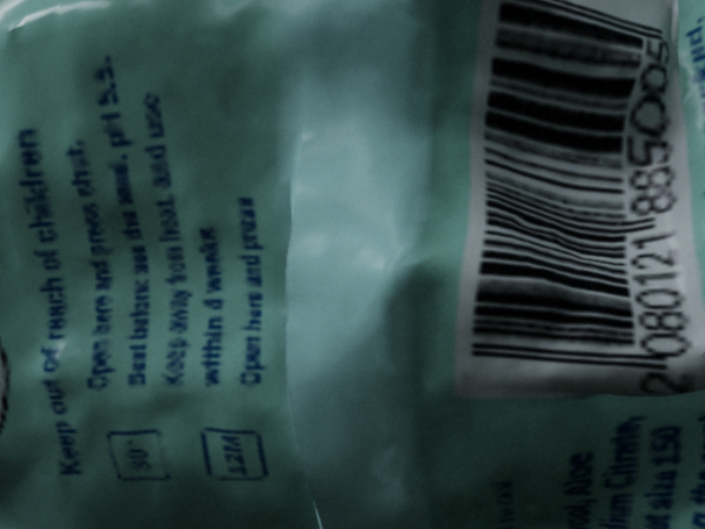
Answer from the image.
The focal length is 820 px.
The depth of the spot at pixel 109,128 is five centimetres.
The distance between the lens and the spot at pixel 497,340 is five centimetres.
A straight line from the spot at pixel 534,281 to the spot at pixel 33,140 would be three centimetres long.
